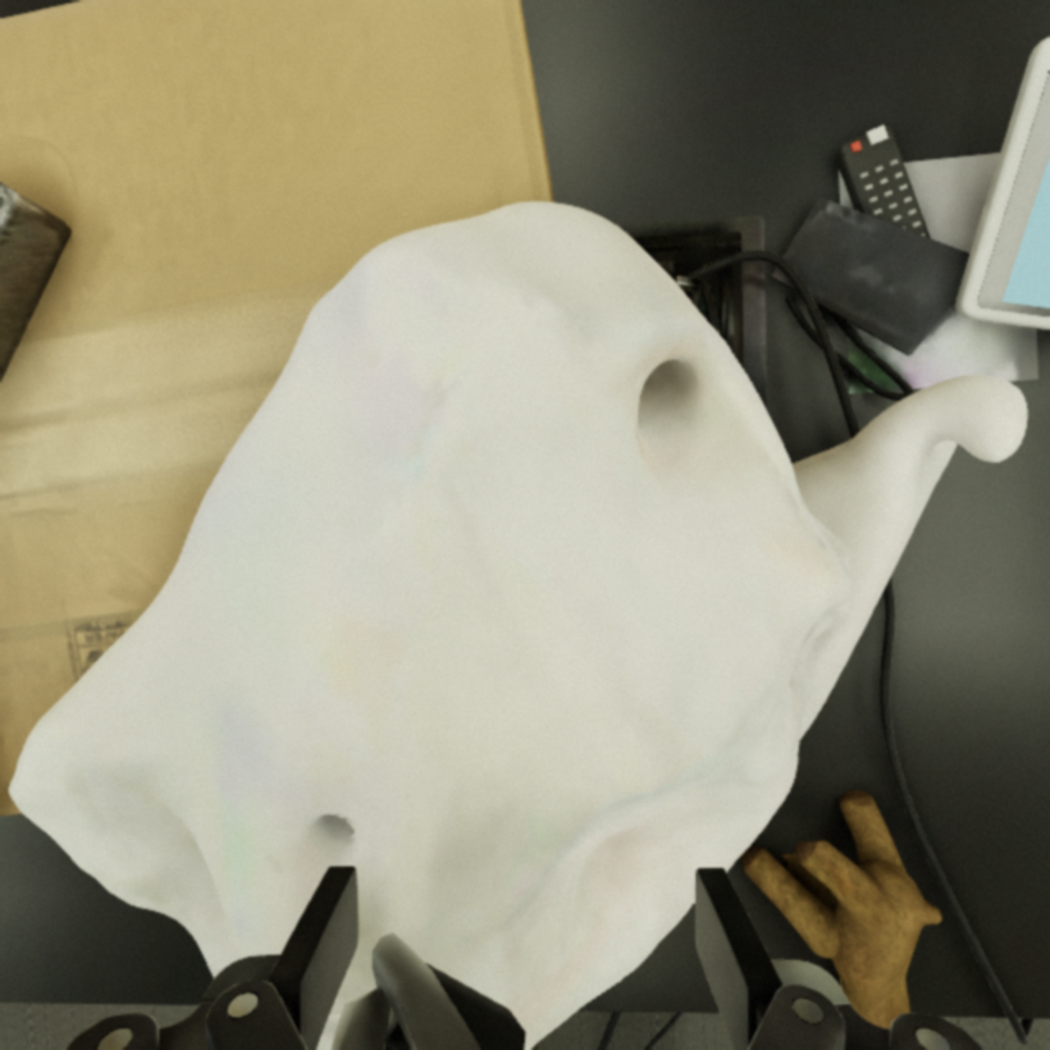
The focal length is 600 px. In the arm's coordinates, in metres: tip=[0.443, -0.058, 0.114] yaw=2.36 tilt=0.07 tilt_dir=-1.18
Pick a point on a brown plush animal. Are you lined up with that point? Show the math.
Brown plush animal: pixel (875, 922)
Spot straight below the gripper: (529, 832)
Offset right in the image ≈ 0.239 m
Offset up in the image ≈ -0.211 m
Image right, in the arm's axes = (cos(yaw), sin(yaw)) = (cos(2.36), sin(2.36)) = (-0.710, 0.704)
Image up, in the arm's axes = (-sin(yaw), cos(yaw)) = (-0.704, -0.710)
Move = offset right · image right + offset up · image up = 0.239 · (-0.710, 0.704) + (-0.211) · (-0.704, -0.710) = (-0.021, 0.318) m
New position = tip + move = (0.443, -0.058) + (-0.021, 0.318) = (0.422, 0.260) m
Length of the move = √((-0.021)² + 0.318²) = 0.319 m
Lined up (within 0.02 m)? 0.319 ≥ 0.02, so no
